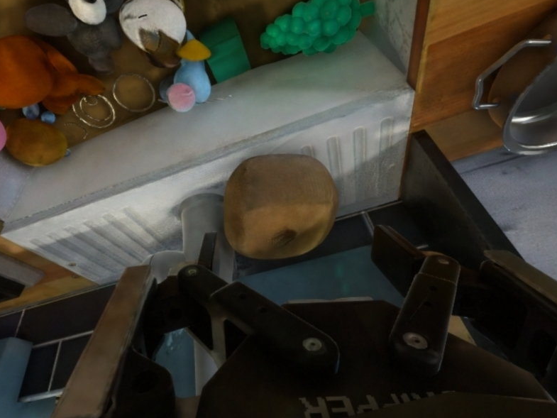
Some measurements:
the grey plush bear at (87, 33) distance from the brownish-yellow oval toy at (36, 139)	11 centimeters
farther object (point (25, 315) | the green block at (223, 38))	point (25, 315)
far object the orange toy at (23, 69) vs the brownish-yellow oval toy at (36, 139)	the brownish-yellow oval toy
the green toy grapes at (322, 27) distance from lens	21 centimeters
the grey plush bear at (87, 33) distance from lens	17 centimeters
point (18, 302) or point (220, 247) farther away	point (18, 302)
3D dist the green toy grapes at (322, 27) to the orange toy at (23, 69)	20 centimeters
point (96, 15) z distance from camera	15 centimeters
